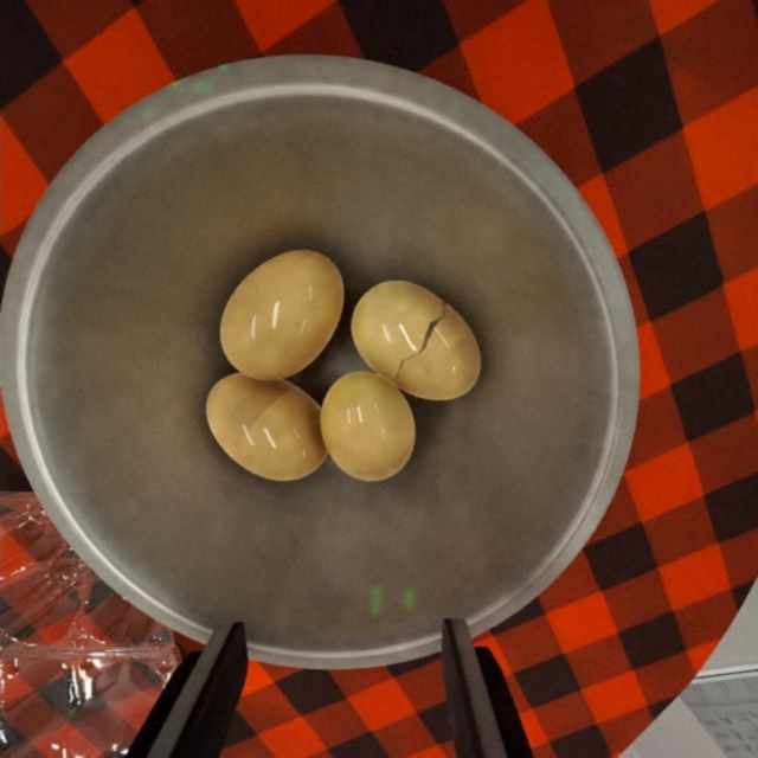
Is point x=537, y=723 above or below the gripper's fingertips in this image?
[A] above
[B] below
B
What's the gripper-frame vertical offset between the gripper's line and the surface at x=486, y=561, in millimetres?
2 mm up
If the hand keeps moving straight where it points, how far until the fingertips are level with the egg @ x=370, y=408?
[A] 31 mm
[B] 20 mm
A
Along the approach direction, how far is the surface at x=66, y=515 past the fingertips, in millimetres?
9 mm
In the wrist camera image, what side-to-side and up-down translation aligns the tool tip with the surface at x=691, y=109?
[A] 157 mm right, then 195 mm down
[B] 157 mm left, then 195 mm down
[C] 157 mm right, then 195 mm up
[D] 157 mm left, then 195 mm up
C
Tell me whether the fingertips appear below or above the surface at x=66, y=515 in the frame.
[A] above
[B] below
B
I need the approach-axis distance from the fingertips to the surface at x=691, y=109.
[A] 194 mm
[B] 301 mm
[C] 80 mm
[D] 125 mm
C
